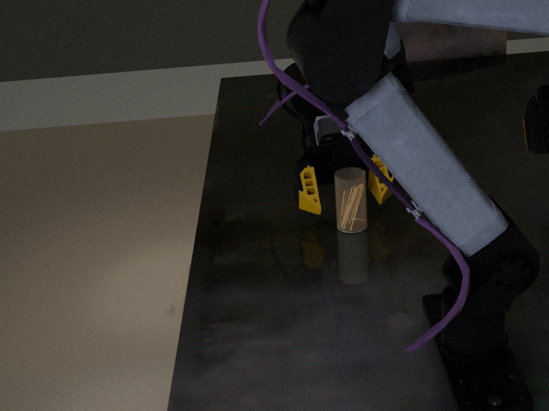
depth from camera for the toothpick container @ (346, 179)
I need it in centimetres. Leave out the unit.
108.6

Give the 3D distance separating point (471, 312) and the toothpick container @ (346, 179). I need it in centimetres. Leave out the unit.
35.4

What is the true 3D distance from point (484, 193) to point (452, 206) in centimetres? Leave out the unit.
3.5

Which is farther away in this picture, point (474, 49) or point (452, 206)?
point (474, 49)

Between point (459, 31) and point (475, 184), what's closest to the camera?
point (475, 184)

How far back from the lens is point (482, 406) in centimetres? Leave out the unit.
75.4

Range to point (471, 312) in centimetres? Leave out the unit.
77.1

